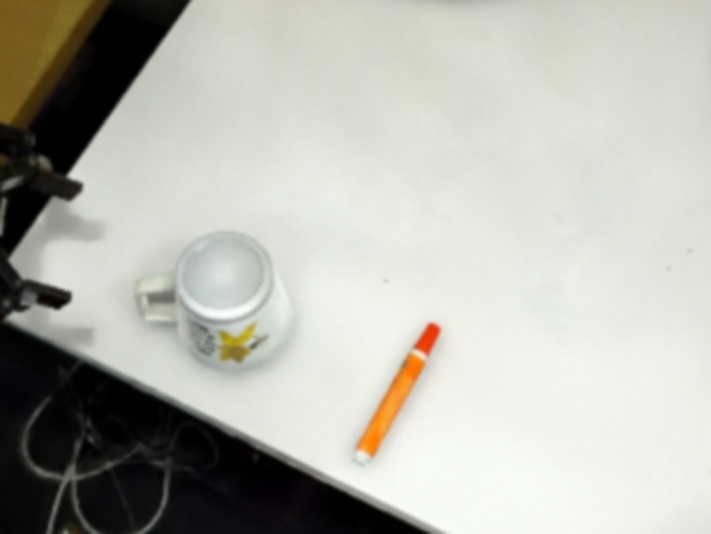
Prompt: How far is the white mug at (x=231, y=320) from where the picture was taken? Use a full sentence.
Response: The camera is separated from the white mug at (x=231, y=320) by 891mm.

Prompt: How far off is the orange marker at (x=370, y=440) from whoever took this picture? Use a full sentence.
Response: From where the picture was taken, the orange marker at (x=370, y=440) is about 918mm away.

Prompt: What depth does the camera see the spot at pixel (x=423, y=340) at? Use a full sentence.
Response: Measured from the camera, the spot at pixel (x=423, y=340) is 958mm away.

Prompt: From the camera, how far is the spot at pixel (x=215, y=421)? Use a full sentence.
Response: The spot at pixel (x=215, y=421) lies at roughly 954mm from the camera.

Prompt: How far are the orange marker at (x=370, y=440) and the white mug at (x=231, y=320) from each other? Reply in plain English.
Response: Straight-line distance, the orange marker at (x=370, y=440) to the white mug at (x=231, y=320): 145mm.

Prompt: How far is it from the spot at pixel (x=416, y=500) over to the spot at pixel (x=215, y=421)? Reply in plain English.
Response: Straight-line distance, the spot at pixel (x=416, y=500) to the spot at pixel (x=215, y=421): 176mm.

